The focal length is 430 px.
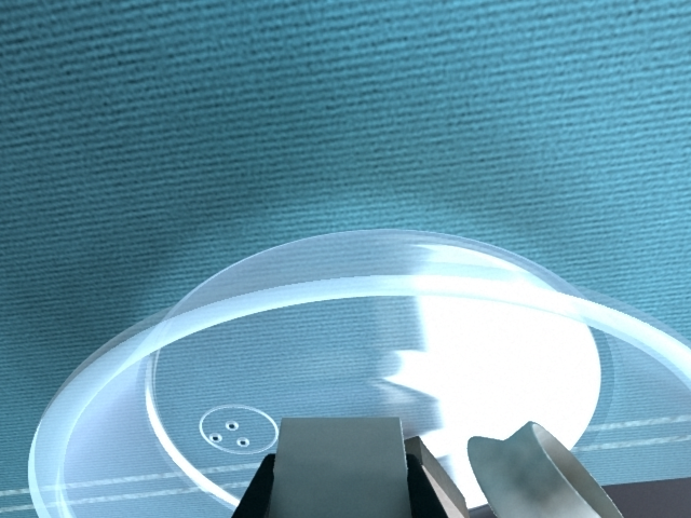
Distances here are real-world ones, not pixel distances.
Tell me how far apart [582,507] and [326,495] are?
10.3cm

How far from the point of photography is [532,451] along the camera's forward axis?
15.6cm

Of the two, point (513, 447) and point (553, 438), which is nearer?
point (513, 447)

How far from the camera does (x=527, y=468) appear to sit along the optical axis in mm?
154

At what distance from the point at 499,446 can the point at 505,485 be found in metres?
0.020

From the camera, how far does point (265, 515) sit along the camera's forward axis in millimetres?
81

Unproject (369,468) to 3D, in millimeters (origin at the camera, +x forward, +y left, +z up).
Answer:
(93, -5, -45)

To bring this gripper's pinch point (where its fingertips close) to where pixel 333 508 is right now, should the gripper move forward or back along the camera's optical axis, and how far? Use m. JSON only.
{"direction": "back", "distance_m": 0.018}

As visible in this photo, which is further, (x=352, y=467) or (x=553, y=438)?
(x=553, y=438)

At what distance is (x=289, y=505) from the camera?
0.086 meters

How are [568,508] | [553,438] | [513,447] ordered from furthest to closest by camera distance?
[553,438] > [513,447] > [568,508]

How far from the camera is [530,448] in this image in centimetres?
15.8

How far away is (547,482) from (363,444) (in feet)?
0.291

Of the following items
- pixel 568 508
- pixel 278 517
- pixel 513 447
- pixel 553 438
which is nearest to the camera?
pixel 278 517

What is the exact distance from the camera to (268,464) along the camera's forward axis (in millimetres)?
95

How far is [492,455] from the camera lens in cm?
16.5

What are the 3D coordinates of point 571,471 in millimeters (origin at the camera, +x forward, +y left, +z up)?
(183, -96, -90)

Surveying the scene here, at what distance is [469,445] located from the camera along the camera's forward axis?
174 mm

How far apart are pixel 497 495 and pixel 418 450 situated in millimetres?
39

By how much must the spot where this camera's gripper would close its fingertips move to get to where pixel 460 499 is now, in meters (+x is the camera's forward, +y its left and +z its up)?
(0.103, -0.056, -0.064)

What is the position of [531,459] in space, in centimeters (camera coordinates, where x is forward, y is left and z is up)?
(15.5, -6.7, -7.2)

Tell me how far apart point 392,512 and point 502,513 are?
0.083 metres

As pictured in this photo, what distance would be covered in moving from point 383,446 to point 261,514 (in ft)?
0.099

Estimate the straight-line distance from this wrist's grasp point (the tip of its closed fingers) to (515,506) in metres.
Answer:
0.081

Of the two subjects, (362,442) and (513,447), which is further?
(513,447)

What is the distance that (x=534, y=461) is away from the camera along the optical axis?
0.153 meters

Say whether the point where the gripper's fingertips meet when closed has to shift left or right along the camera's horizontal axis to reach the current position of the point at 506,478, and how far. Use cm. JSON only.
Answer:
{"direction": "right", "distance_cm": 5.9}
